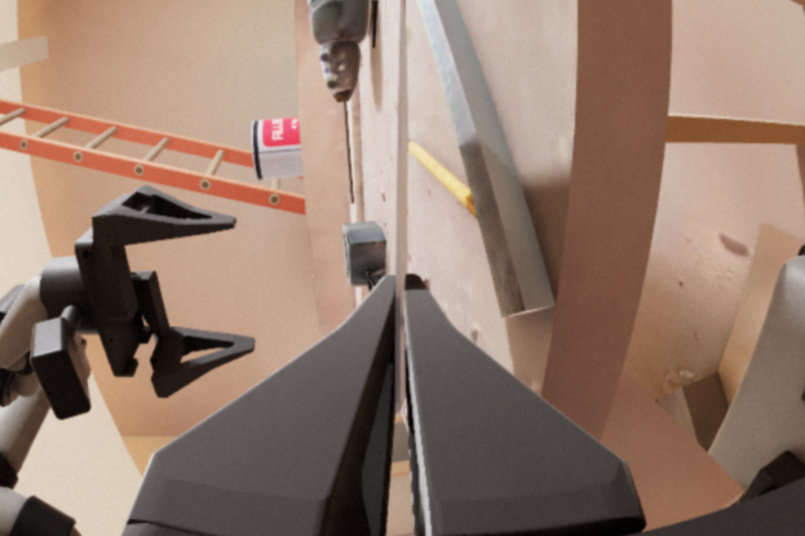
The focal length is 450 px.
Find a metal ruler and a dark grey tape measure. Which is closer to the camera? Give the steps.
Metal ruler: at (470, 127), depth ≈ 17.6 cm
Dark grey tape measure: at (363, 256), depth ≈ 47.8 cm
Depths: 17.6 < 47.8
Closer: metal ruler
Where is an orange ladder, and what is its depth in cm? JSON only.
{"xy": [275, 198], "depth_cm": 146.3}
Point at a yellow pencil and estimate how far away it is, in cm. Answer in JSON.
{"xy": [438, 168], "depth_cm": 24.8}
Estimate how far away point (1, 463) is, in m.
0.305
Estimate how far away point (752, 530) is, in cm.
2.5
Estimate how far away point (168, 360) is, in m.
0.275
